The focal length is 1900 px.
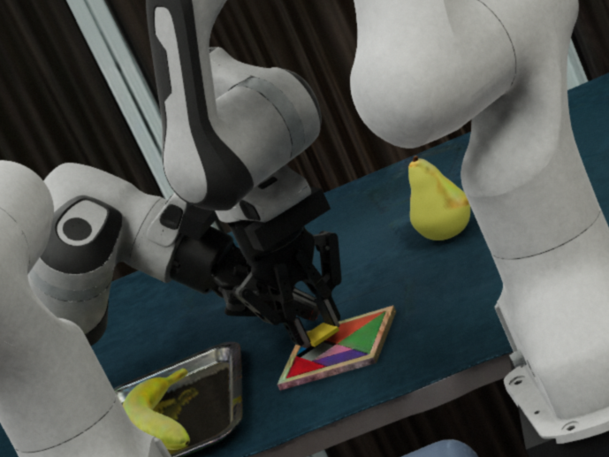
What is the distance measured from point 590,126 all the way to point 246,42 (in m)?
0.637

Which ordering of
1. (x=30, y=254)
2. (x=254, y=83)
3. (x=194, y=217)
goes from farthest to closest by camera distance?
(x=194, y=217) → (x=254, y=83) → (x=30, y=254)

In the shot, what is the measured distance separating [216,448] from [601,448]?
1.493 feet

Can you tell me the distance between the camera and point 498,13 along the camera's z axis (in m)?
1.668

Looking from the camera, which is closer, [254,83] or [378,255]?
[254,83]

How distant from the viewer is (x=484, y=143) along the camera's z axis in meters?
1.737

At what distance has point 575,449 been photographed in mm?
1696

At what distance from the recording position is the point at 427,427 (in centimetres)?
308.1

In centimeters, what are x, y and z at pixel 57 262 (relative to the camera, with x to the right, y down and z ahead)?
(-27.3, 3.8, 211.1)

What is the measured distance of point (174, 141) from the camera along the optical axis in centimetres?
190.3

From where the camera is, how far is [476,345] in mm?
1993

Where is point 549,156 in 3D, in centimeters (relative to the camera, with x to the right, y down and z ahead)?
(21.9, -6.4, 170.0)

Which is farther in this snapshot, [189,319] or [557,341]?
[189,319]

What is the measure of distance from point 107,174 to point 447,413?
1.037 meters

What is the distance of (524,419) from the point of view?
5.738 ft

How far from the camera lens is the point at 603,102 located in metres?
2.497

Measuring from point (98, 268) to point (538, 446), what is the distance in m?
0.630
